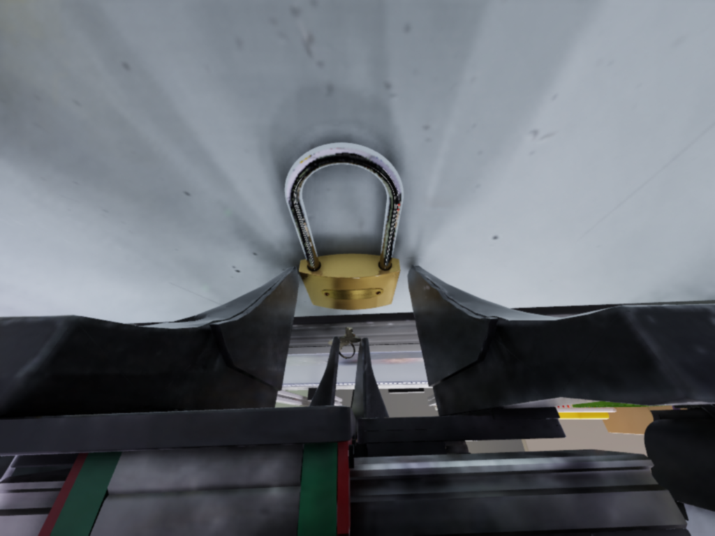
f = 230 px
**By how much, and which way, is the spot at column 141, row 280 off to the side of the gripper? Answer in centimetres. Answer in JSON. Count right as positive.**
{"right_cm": -14.8}

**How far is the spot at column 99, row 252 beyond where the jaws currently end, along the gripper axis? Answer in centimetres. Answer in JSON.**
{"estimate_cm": 0.6}

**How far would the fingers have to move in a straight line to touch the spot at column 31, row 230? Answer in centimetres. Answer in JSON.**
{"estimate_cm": 16.7}

